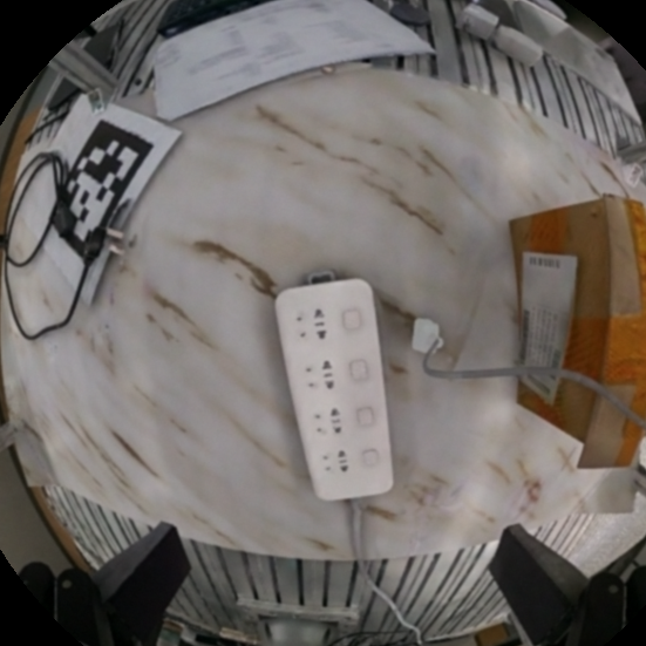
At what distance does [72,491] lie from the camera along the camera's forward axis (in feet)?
0.985

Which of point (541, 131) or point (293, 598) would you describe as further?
point (293, 598)

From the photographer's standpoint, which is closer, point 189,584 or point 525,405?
point 525,405

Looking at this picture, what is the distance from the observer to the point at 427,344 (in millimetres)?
200

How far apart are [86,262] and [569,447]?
2.097 ft

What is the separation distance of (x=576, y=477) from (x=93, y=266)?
2.399ft

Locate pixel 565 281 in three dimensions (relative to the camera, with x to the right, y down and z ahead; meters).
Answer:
(0.183, -0.035, 0.152)

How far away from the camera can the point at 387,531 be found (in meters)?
0.270

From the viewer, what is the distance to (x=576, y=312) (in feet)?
0.482

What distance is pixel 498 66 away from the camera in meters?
0.198

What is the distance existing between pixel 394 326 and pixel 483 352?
9.7cm

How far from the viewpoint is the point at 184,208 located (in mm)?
238

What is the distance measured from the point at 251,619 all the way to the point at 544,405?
1.999 feet

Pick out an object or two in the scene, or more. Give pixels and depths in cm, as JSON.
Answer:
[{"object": "cardboard box", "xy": [563, 252], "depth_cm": 15.5}, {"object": "white plug", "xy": [421, 344], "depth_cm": 20.5}, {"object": "white power strip", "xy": [328, 311], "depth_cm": 21.4}, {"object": "grey cord", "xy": [442, 373], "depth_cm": 14.2}, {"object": "printed paper sheet", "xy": [287, 39], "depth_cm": 20.6}, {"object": "black power cord", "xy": [65, 232], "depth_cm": 23.1}]

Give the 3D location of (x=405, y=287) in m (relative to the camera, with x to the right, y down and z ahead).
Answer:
(0.072, -0.032, 0.238)

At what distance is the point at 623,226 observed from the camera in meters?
0.097

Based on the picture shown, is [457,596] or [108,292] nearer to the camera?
[108,292]

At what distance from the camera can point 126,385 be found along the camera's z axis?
26.1 centimetres
